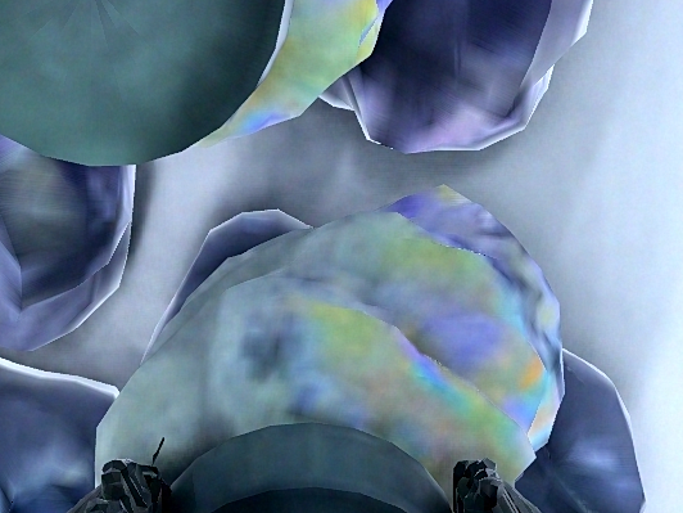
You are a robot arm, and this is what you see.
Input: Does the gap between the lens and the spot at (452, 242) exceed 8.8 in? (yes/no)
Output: No.
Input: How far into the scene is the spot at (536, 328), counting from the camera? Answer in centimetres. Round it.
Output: 12 cm.
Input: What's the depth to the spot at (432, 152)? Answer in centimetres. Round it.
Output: 15 cm.
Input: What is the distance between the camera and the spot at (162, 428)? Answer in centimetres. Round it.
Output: 10 cm.
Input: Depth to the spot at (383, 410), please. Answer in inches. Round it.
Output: 4 in.
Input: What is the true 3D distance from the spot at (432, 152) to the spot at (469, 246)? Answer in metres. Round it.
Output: 0.04 m.
